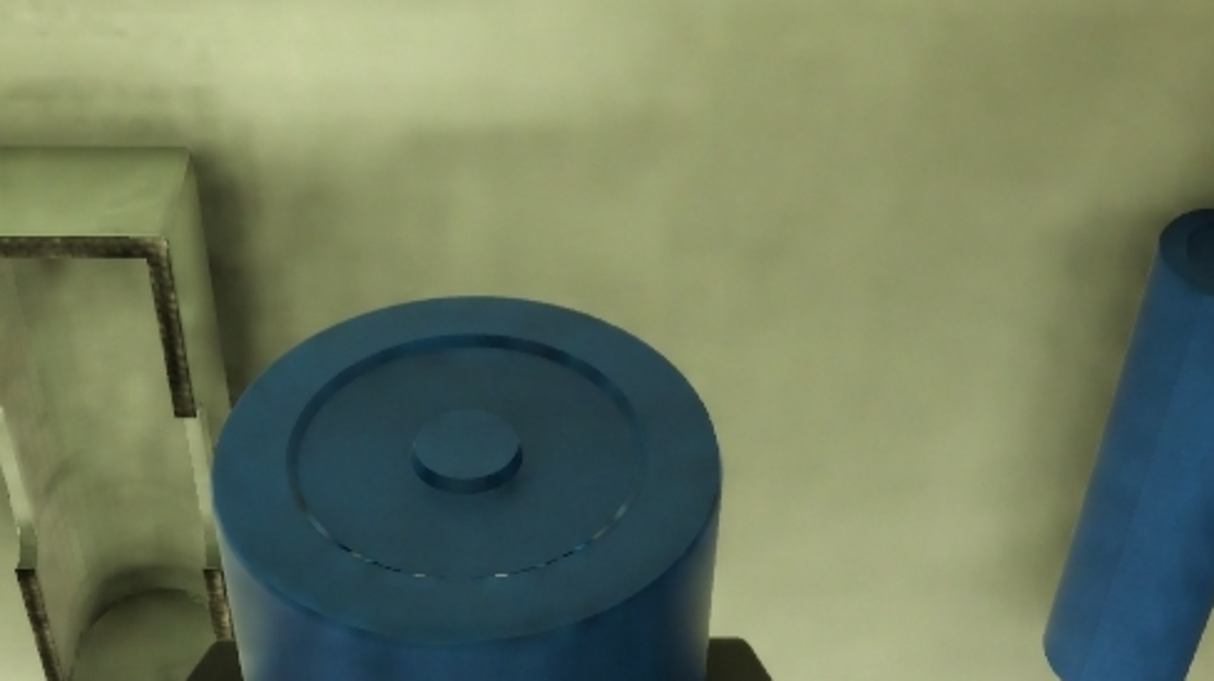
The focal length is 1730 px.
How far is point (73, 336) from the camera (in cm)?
15.3
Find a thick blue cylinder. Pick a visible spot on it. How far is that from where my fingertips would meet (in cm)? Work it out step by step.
Where the fingertips would meet: at (461, 679), depth ≈ 13.6 cm
Thick blue cylinder: at (531, 652), depth ≈ 9.9 cm
Ahead = object depth - fingertip depth = 9.9 - 13.6 = -3.7 cm
Right of the fingertips ≈ 0.6 cm
Down from the fingertips ≈ -0.6 cm
Distance = sqrt(ahead^2 + right^2 + down^2) = sqrt((-3.7)^2 + 0.6^2 + (-0.6)^2) = 3.8 cm
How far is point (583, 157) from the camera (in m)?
0.142
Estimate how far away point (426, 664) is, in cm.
9.9
